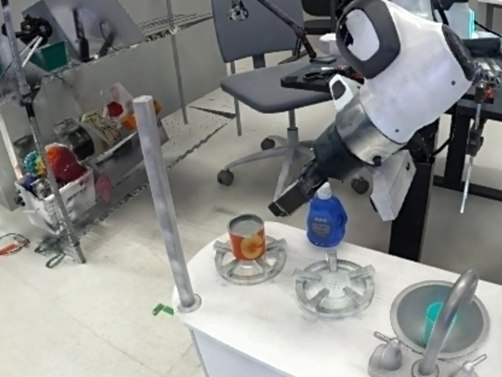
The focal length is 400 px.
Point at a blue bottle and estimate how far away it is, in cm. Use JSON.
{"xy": [332, 219], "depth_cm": 71.3}
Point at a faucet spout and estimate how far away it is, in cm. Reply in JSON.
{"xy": [466, 286], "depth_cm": 41.7}
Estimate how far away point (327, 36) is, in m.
1.070
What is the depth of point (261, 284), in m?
0.681
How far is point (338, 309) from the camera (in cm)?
60.2
